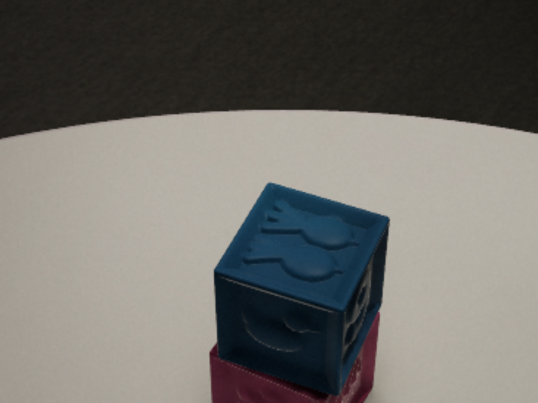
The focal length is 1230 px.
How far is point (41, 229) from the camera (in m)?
0.622
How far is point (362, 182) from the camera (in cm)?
66.0
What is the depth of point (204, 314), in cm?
58.9
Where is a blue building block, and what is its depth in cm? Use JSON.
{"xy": [314, 282], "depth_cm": 46.8}
